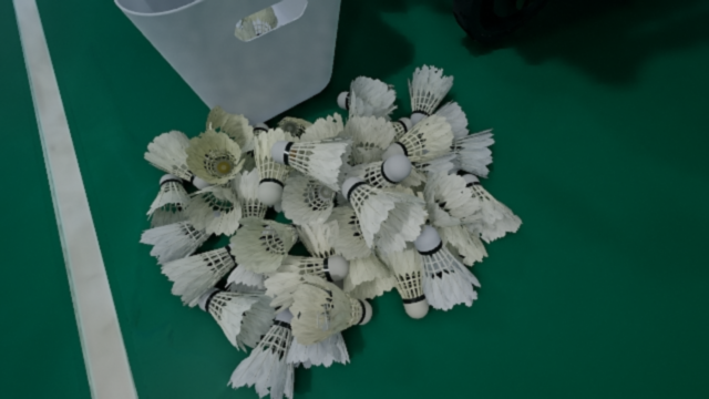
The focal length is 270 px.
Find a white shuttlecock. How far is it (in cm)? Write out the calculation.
Position in the image: (392, 205)
Opposite edges: (358, 222), (413, 196)
Span in the image = sqrt((413 - 358)^2 + (222 - 196)^2) = 61 px
Physical span ≈ 5.3 cm
Distance = focal length * physical span / span in the image = 270 * 5.3 / 61 = 23.5 cm
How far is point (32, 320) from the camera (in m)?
0.326
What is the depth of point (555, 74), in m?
0.437
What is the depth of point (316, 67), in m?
0.377
